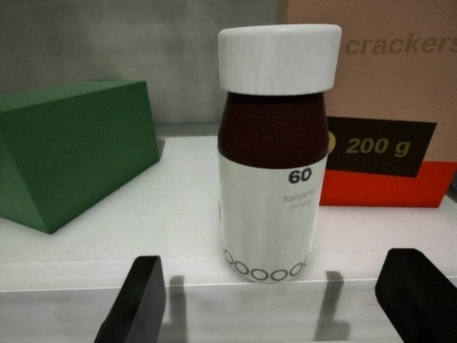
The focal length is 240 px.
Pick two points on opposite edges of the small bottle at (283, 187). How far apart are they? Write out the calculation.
Real size ≈ 4.5 cm
Edge pixels: (219, 187), (321, 187)
Size in pixels = 321 - 219 = 102 px
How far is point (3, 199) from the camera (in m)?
0.160
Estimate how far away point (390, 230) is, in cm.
15.4
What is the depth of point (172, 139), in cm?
31.2
